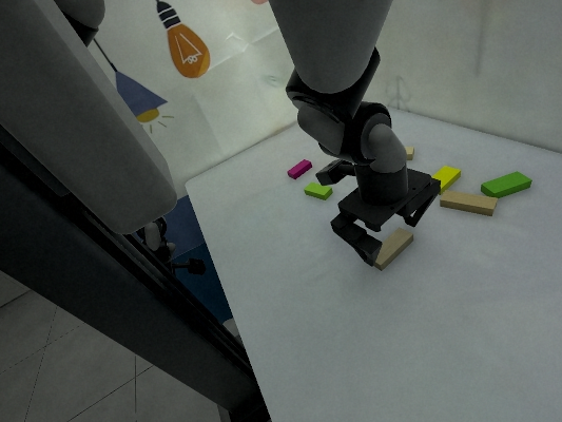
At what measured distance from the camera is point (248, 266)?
0.491m

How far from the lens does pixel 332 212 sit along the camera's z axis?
1.704 feet

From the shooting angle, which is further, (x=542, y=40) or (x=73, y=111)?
(x=542, y=40)

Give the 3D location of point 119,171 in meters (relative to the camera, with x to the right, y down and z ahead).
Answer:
(-0.182, -0.045, 0.313)

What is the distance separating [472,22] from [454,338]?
0.509 m

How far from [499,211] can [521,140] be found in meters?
0.187

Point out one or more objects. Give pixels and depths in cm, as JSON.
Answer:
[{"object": "long light green block", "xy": [320, 189], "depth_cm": 56.0}]

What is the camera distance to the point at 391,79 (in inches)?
27.31

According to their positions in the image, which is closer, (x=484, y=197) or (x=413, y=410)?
(x=413, y=410)

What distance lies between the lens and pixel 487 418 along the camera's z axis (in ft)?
0.824

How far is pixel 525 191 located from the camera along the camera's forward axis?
412 millimetres

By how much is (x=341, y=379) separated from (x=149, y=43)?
0.762 metres

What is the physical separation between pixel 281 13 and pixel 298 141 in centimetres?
67.2

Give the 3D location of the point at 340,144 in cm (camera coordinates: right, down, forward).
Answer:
(5.4, -6.2, 25.4)

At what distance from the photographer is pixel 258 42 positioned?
2.434 feet

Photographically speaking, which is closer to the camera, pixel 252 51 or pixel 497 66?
pixel 497 66

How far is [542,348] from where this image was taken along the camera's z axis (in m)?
0.274

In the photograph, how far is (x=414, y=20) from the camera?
0.561 m
